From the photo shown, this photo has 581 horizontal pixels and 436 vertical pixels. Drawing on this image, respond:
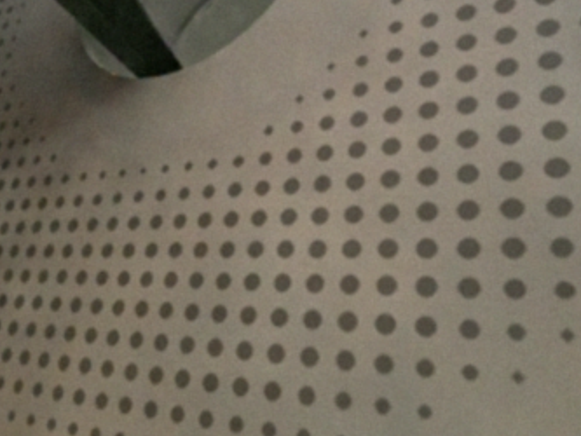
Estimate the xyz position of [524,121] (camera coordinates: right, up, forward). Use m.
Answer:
(0.027, 0.011, 0.064)

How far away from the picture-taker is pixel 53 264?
0.287 ft

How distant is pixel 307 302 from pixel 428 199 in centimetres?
2.0

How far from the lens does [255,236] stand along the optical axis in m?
0.073

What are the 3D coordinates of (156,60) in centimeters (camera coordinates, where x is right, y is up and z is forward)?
(-2.5, 2.9, 9.2)

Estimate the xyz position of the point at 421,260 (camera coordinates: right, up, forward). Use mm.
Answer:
(15, -5, 63)

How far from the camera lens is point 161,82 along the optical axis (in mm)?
90

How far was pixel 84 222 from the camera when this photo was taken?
0.087 meters

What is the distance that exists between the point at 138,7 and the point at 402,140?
0.161ft

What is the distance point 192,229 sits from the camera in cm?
7.8

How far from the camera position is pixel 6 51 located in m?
0.114

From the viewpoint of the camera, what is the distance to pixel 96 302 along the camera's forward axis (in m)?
0.081

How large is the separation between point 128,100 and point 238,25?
86mm

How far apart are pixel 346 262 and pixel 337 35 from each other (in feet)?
0.114

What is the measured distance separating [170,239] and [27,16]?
7.5 cm

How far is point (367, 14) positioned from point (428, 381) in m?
0.051

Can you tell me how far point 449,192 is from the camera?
6.5 centimetres

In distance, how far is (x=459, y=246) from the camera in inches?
2.45
